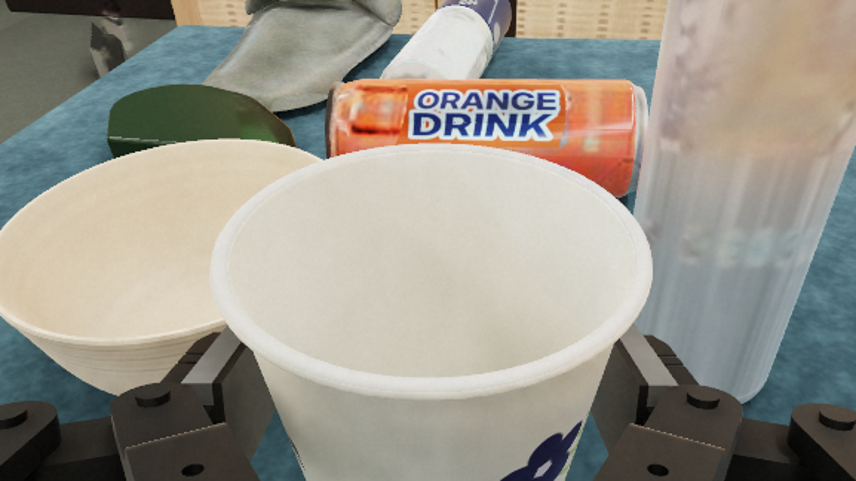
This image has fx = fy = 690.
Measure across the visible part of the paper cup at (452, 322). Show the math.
Real size ≈ 6.2 cm
Edges: (218, 310), (625, 332)
Size in pixels = √((625 − 218)² + (332 − 310)²) = 408 px
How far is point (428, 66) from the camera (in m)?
0.371
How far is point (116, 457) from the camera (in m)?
0.100
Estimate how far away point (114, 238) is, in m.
0.273
